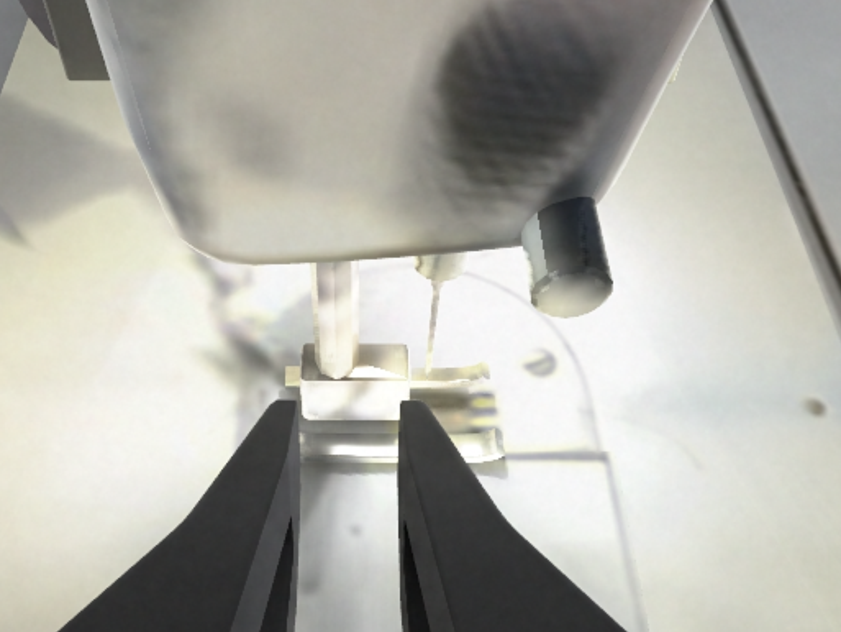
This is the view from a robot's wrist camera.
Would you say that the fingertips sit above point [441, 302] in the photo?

No.

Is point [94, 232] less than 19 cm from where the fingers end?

Yes.

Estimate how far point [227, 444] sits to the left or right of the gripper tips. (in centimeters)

2.1 left

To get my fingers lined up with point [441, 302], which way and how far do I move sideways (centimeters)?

1.7 right

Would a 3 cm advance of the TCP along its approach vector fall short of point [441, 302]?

Yes.

